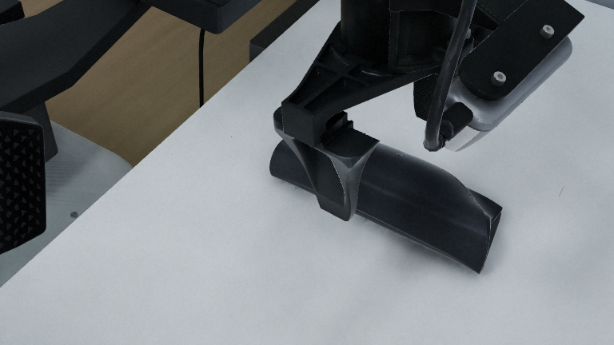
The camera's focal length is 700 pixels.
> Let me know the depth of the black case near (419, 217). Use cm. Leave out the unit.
49.7
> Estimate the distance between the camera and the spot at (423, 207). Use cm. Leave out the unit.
49.6
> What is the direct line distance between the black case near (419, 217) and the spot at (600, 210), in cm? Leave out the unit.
16.4
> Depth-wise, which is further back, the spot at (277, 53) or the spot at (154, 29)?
spot at (154, 29)
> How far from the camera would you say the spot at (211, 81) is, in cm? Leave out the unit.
181.7
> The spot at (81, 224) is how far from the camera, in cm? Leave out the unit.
51.8
